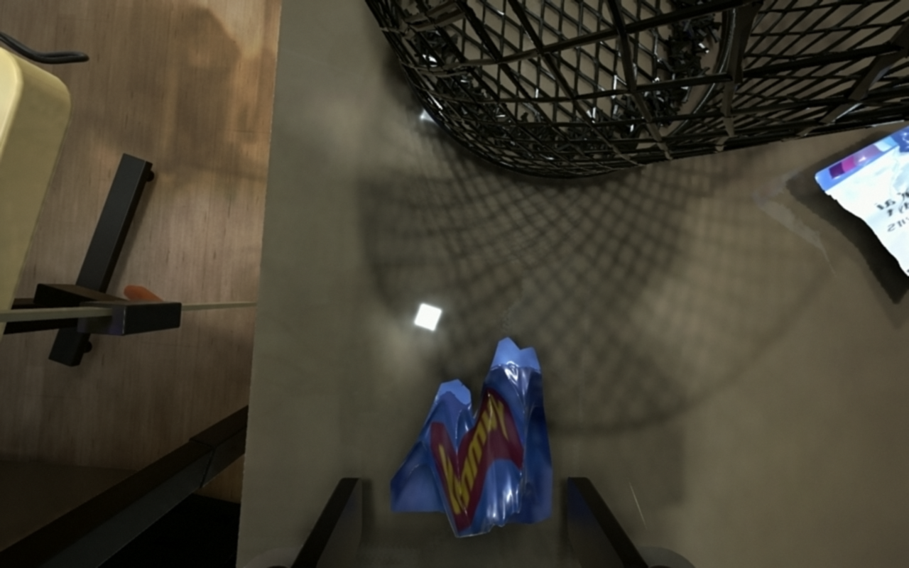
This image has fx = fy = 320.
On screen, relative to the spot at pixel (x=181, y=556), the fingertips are higher.
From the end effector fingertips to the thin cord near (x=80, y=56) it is 36.2 cm.
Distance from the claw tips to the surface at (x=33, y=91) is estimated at 30.0 cm.
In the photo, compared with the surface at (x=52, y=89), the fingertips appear lower.
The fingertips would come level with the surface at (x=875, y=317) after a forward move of 0.5 cm.
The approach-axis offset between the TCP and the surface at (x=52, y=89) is 6.4 cm.
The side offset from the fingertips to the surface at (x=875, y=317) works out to 15.9 cm right.
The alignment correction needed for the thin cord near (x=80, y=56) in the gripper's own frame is 25.9 cm left and 23.3 cm up.
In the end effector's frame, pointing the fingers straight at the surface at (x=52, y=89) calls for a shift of 23.3 cm left and 18.8 cm up.
